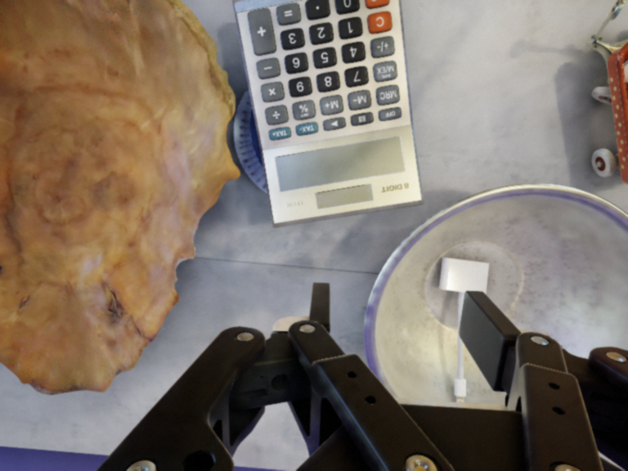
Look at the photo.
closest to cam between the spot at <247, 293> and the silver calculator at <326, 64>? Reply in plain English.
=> The silver calculator at <326, 64> is closer to the camera.
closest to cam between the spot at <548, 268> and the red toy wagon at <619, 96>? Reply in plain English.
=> The red toy wagon at <619, 96> is closer to the camera.
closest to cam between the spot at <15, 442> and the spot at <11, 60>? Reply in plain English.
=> The spot at <11, 60> is closer to the camera.
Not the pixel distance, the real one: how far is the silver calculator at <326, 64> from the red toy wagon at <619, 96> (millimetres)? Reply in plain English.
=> About 192 mm.
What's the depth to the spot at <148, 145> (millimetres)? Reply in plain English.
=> The camera is 296 mm from the spot at <148, 145>.
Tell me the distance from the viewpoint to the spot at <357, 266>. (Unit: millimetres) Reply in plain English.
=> About 330 mm from the camera.
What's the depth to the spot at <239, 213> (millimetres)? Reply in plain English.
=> Maybe 319 mm.
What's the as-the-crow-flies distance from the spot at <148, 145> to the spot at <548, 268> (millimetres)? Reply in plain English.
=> They're about 330 mm apart.
